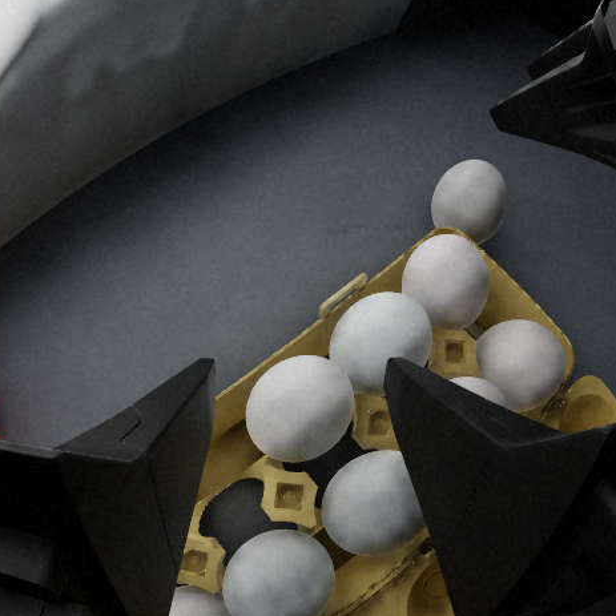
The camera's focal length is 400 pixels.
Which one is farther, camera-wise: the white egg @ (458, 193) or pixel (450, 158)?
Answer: pixel (450, 158)
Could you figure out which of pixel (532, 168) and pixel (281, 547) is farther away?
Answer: pixel (532, 168)
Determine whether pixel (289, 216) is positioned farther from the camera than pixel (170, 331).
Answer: yes
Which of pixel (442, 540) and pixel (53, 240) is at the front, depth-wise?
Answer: pixel (442, 540)
